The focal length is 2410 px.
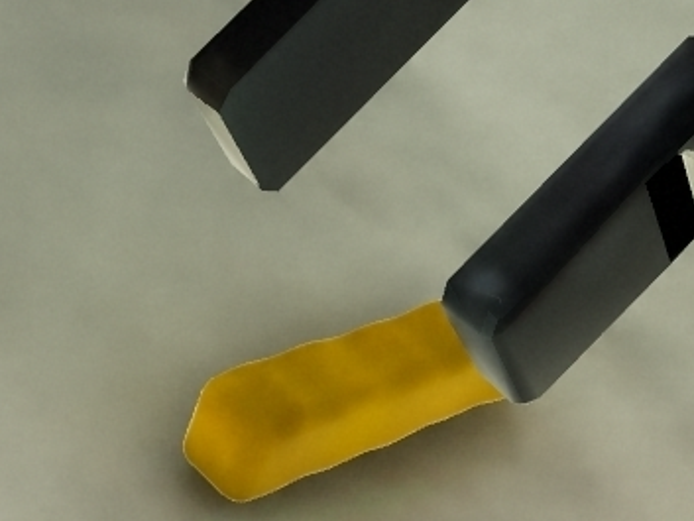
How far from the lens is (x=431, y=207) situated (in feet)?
1.12

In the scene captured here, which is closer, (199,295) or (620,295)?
(620,295)

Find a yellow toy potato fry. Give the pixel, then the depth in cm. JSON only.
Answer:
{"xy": [388, 360], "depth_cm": 28.8}

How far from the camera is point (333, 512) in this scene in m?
0.28

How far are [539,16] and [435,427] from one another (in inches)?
4.54

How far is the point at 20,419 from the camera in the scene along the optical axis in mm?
279

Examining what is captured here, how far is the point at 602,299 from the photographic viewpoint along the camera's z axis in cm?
24.3

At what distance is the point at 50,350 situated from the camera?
29.0 centimetres

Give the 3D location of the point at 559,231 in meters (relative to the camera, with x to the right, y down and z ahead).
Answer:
(0.021, -0.003, 0.233)

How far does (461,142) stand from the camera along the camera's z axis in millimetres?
359

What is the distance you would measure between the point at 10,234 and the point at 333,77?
0.203 ft

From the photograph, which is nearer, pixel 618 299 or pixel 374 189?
pixel 618 299

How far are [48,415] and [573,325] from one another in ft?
0.23

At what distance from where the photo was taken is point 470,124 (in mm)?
364

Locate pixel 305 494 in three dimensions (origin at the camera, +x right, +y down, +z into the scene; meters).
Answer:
(-0.005, 0.028, 0.285)

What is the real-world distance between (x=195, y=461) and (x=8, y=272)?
0.129 feet

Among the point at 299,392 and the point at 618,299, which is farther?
the point at 299,392

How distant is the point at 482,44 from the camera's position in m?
0.38
